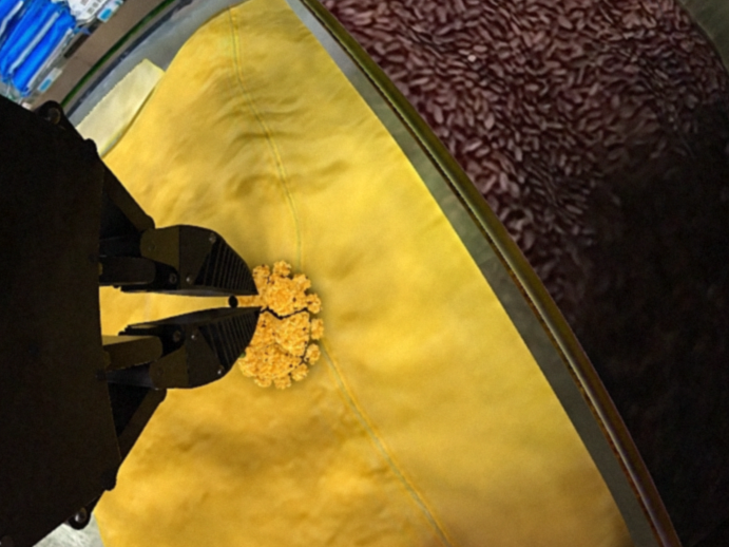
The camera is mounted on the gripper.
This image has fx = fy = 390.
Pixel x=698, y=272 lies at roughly 205 mm from the camera.
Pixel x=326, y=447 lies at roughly 179 mm from the camera.
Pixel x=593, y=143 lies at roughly 249 mm from the camera.
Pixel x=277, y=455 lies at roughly 186 mm from the camera.
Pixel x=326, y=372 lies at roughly 194 mm from the camera.
